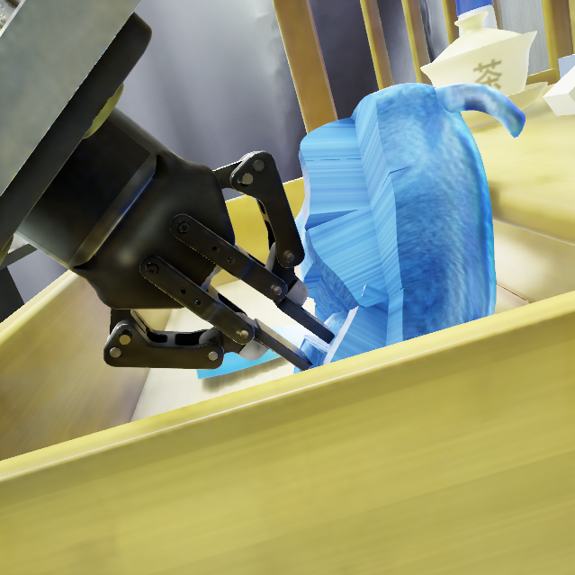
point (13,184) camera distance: 155 mm.
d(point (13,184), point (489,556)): 196 mm.
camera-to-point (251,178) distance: 242 mm.
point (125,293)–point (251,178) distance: 83 mm.
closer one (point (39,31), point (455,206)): Point (39,31).
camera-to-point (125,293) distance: 245 mm.
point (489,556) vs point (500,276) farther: Point (500,276).
